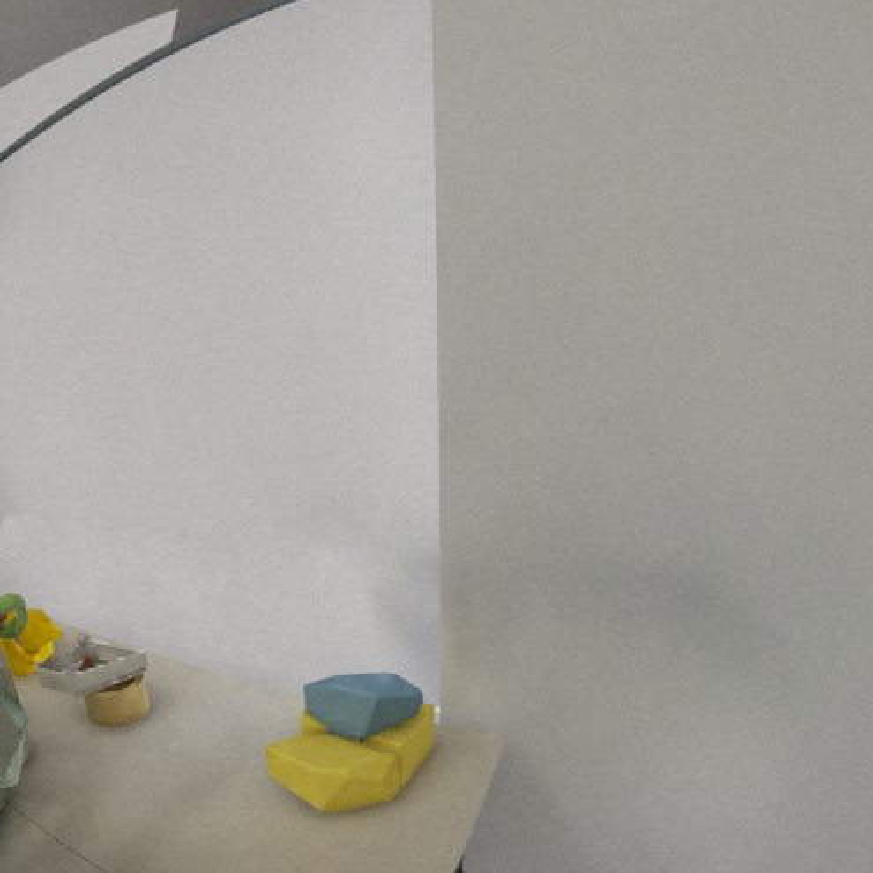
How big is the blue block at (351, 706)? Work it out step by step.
Real size ≈ 12.8 cm
Edges: (306, 712), (423, 699)
Apparent size = √((423 - 306)² + (712 - 699)²) = 118 px
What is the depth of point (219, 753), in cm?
60.5
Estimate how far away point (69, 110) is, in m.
0.996
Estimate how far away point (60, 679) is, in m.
0.600
